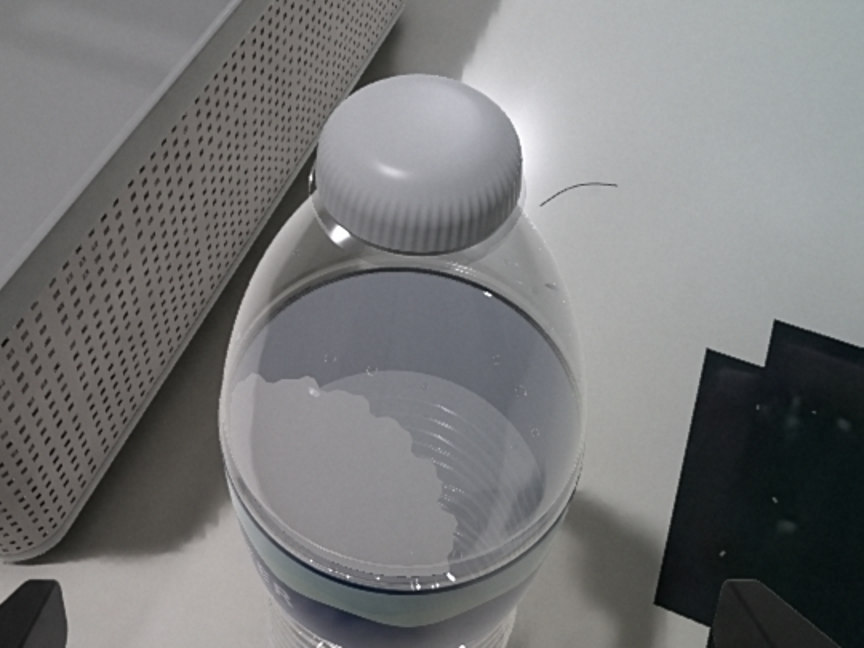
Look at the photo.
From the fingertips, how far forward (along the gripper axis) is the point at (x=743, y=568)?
12.6 centimeters
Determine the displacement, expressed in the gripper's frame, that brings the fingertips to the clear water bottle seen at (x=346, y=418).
0.6 centimeters left / 2.1 centimeters up / 1.3 centimeters forward
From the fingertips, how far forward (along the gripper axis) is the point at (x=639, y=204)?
26.5 centimeters
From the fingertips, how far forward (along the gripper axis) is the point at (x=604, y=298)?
22.1 centimeters
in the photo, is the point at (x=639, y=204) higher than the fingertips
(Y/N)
Y
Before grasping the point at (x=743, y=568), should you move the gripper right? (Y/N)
Y
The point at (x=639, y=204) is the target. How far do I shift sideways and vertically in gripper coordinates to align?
11.5 centimeters right / 4.6 centimeters down
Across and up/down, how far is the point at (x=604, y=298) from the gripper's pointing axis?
9.1 centimeters right / 6.8 centimeters down
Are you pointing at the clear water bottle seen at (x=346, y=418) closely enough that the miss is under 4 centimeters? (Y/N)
Y
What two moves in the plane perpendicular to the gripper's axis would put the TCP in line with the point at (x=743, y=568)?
11.6 centimeters right / 11.3 centimeters down
